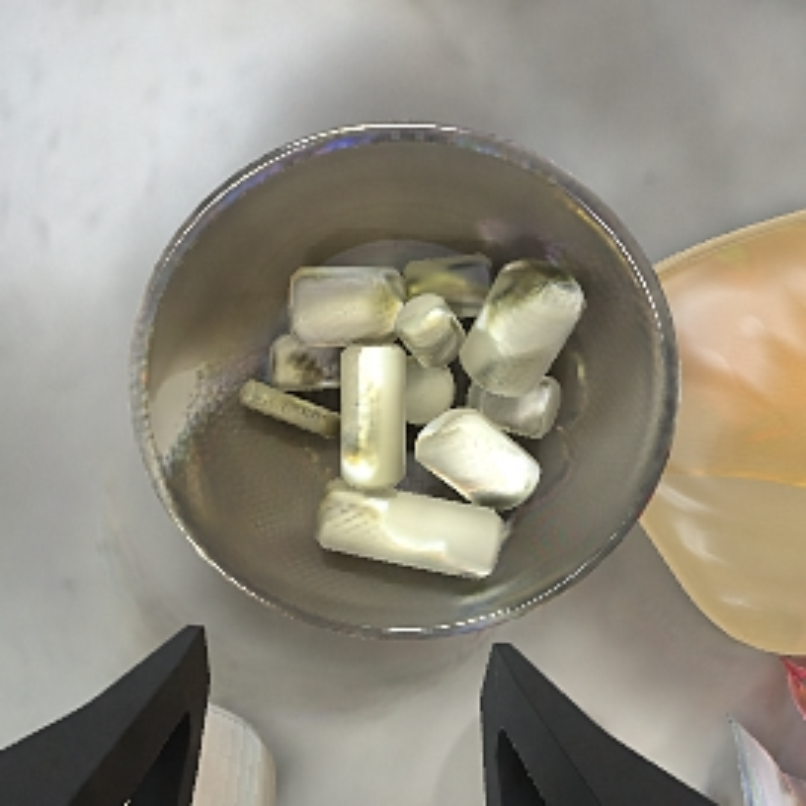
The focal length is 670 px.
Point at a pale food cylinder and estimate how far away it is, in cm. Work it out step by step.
Location: (398, 537)
Edge pixels: (317, 510), (500, 547)
Size in pixels = √((500 − 317)² + (547 − 510)²) = 187 px
Physical size ≈ 5.4 cm
Distance from the camera = focal length × physical size / size in pixels = 670 × 5.4 / 187 = 19.3 cm
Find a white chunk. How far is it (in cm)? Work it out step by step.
Location: (360, 434)
Edge pixels: (373, 344), (373, 488)
Size in pixels = 488 − 344 = 144 px
Physical size ≈ 4.1 cm
Distance from the camera = focal length × physical size / size in pixels = 670 × 4.1 / 144 = 19.1 cm
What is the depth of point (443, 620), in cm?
20.0
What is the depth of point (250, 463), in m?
0.207
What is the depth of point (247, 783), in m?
0.252
